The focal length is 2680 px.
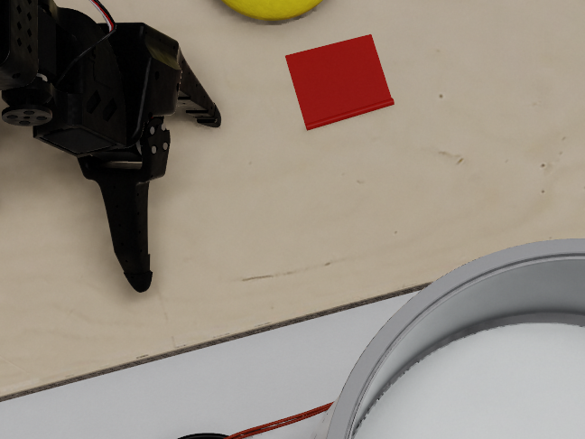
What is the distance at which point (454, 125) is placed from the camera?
4.716 feet

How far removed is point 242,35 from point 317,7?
44 mm

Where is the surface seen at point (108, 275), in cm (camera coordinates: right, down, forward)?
(-9.6, 2.9, 139.7)

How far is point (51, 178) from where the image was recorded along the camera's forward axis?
4.627 feet

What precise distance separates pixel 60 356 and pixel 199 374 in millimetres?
73

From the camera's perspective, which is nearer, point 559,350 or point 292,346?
point 559,350

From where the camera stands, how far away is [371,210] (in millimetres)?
1419

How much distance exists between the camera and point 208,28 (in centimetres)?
144.3

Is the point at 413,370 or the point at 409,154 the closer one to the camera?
the point at 413,370

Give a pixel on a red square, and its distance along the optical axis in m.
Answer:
(338,81), 1.439 m

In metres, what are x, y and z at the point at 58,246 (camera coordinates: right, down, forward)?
(-0.122, 0.014, 1.399)

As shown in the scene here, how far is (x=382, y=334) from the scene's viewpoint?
1.17m

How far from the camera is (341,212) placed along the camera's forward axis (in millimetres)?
1417

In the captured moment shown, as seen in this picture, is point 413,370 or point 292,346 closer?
point 413,370

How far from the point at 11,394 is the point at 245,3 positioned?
243 millimetres

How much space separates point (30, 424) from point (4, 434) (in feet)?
0.05

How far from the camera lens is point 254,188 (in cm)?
141.8

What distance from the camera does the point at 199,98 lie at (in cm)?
139.9
